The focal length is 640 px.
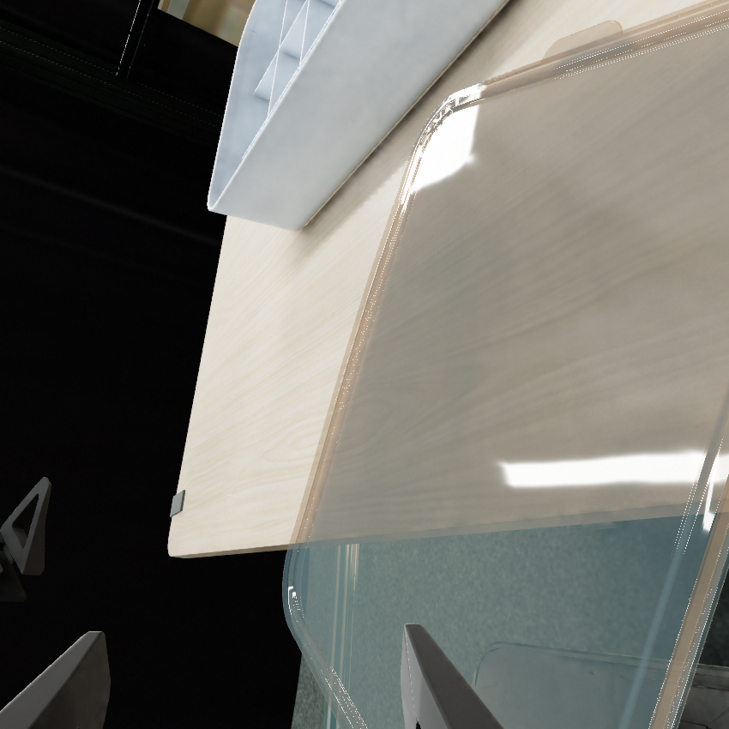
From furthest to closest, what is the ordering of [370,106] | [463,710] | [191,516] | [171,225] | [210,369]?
[171,225] → [210,369] → [191,516] → [370,106] → [463,710]

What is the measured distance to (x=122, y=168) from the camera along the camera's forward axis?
5.654 feet

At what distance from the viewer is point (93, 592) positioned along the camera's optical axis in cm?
137.5

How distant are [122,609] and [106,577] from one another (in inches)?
3.12

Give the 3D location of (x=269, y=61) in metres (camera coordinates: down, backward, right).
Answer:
(-0.297, -0.594, -0.093)

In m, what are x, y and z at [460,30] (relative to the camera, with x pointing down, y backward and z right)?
(-0.180, -0.334, 0.051)

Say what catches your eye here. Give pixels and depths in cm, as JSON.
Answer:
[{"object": "divided plastic box", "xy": [394, 20], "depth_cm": 32.4}]

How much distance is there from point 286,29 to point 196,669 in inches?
54.69

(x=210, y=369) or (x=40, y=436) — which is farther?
(x=40, y=436)

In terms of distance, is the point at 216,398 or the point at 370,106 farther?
the point at 216,398

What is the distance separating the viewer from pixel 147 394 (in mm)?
1590

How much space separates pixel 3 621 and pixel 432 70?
140.1 centimetres

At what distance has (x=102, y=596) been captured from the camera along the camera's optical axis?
4.541 ft

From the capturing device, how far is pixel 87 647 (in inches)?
4.27

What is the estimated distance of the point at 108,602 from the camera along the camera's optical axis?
1392mm

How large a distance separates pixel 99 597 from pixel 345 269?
48.77 inches

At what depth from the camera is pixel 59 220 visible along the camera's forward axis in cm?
154.7

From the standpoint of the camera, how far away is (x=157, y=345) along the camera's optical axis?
5.266 ft
